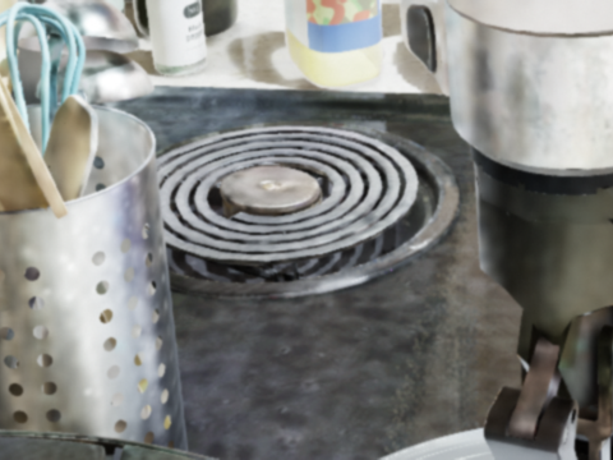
Along the camera's viewing axis, the perforated steel utensil holder at pixel column 70, row 320 is 76 cm out.
The direct distance between the surface at column 525, row 7 and the perforated steel utensil holder at pixel column 70, row 320 works out to 32 cm.
Ranking the surface at column 547, row 100 and the surface at column 478, row 276 by depth, the farther comes out as the surface at column 478, row 276.
Straight-line distance, the light blue whisk at pixel column 60, row 23 to the surface at column 166, row 44: 62 cm.
